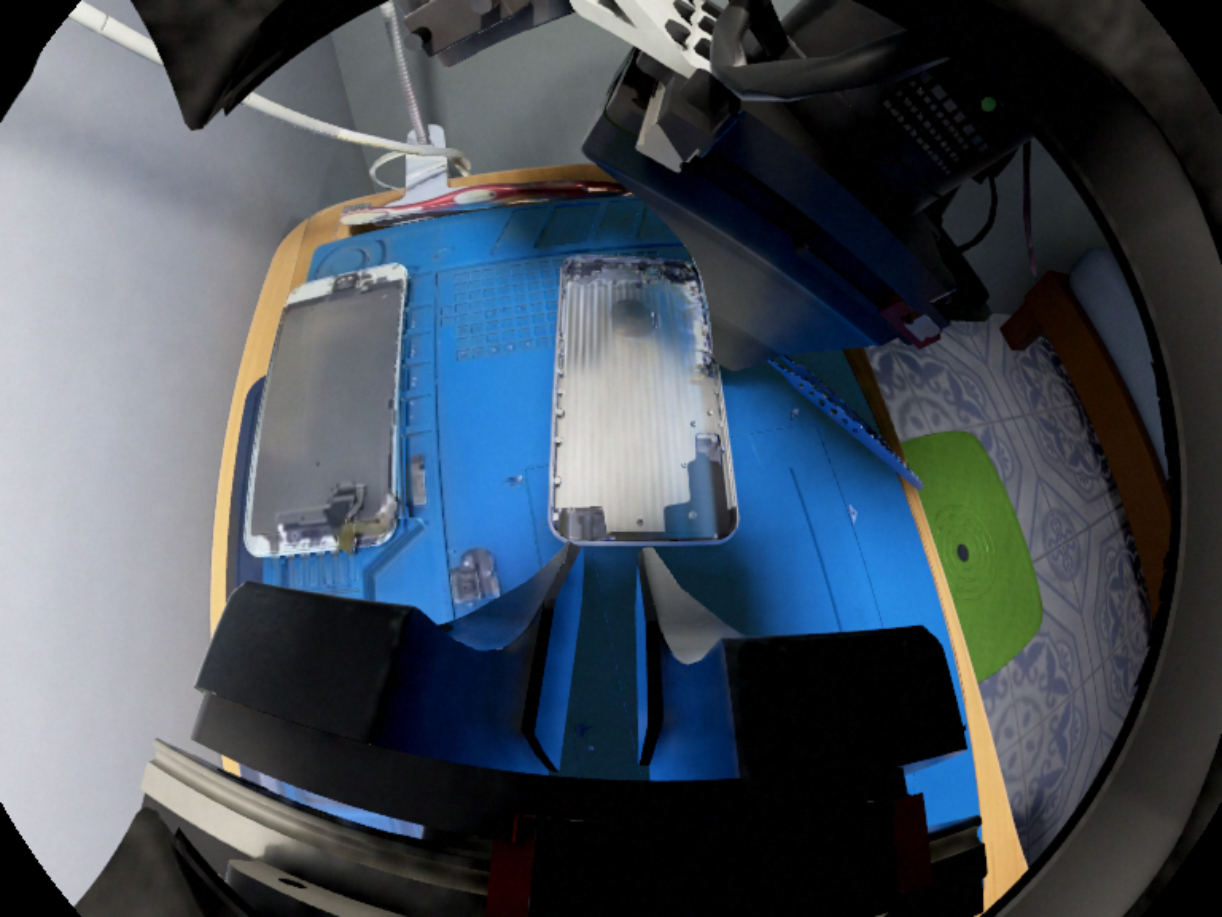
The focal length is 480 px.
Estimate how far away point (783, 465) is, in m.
0.211
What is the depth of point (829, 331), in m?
0.132
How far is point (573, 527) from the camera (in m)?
0.189
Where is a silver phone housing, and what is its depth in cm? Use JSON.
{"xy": [614, 430], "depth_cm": 20.9}
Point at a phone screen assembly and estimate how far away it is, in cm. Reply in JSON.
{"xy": [346, 475], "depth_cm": 17.8}
